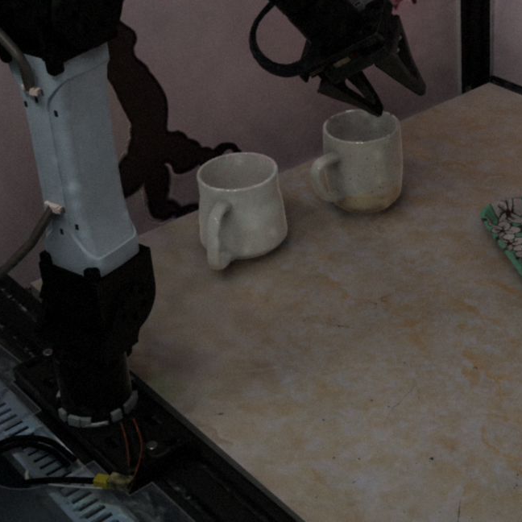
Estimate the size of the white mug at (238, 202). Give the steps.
Real size ≈ 12.1 cm
Edges: (231, 153), (248, 258)
Size in pixels = √((248 − 231)² + (258 − 153)²) = 106 px
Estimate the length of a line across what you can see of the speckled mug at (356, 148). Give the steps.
Real size ≈ 12.3 cm
Edges: (356, 108), (356, 213)
Size in pixels = 213 − 108 = 105 px
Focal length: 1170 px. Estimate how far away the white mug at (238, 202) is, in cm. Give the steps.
Depth = focal length × real size / size in pixels = 1170 × 12.1 / 106 = 133.6 cm
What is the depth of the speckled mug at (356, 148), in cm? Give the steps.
Depth = focal length × real size / size in pixels = 1170 × 12.3 / 105 = 137.1 cm
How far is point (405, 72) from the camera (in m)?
1.156
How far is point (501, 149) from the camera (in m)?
1.463
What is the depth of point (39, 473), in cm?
96.4
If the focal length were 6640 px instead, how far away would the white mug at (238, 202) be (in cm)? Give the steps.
Depth = focal length × real size / size in pixels = 6640 × 12.1 / 106 = 758.0 cm
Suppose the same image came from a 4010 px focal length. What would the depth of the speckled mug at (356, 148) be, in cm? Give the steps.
Depth = focal length × real size / size in pixels = 4010 × 12.3 / 105 = 469.7 cm
